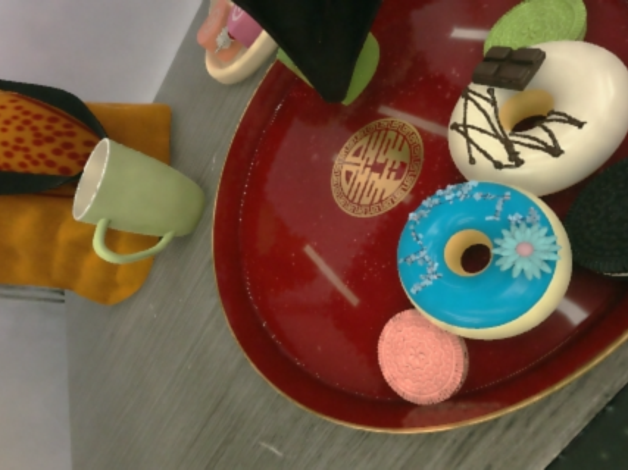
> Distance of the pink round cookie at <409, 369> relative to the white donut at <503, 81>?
around 5.4 inches
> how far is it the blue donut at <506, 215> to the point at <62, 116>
around 17.8 inches
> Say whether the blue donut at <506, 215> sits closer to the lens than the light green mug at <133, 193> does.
yes
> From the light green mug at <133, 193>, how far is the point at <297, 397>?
around 9.3 inches
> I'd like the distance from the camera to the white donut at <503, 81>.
around 5.2 inches
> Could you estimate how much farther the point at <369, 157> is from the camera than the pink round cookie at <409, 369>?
around 2.5 inches
